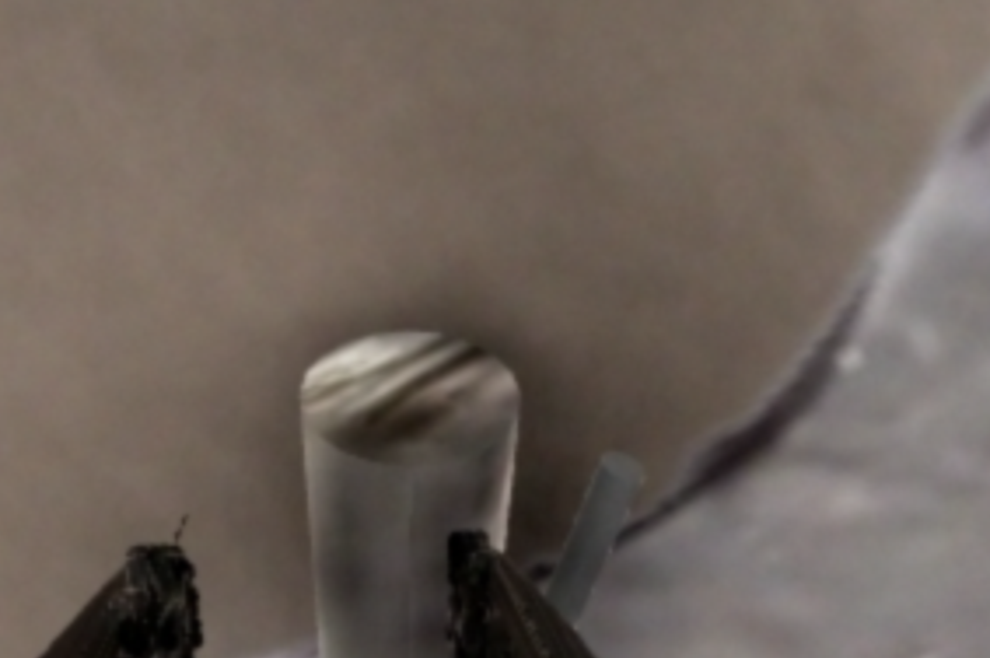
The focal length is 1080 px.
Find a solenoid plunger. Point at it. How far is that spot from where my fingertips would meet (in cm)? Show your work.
Where the fingertips would meet: at (318, 598), depth ≈ 9.6 cm
Solenoid plunger: at (407, 421), depth ≈ 9.4 cm
Ahead = object depth − fingertip depth = 9.4 − 9.6 = -0.2 cm
Right of the fingertips ≈ 0.8 cm
Down from the fingertips ≈ -1.6 cm
Straight-line distance = √(ahead² + right² + down²) = √((-0.2)² + 0.8² + (-1.6)²) = 1.8 cm
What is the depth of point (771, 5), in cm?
9.4
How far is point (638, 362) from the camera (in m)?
0.110
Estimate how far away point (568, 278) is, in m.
0.105
